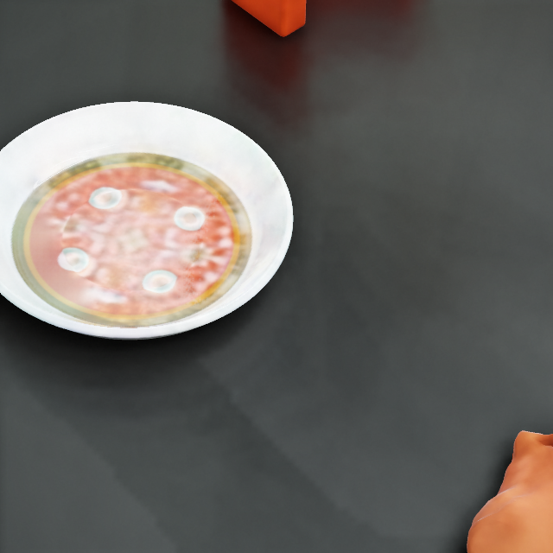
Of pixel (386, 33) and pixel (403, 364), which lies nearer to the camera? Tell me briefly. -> Closer: pixel (403, 364)
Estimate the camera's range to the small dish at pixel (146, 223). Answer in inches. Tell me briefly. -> Maybe 23 inches.
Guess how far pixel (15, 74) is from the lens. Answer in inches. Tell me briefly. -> Around 25 inches.
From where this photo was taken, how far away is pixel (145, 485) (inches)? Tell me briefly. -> Roughly 21 inches.
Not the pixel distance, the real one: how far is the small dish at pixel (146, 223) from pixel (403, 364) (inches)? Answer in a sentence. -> My estimate is 3 inches.
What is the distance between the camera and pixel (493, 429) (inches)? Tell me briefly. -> Approximately 21 inches.
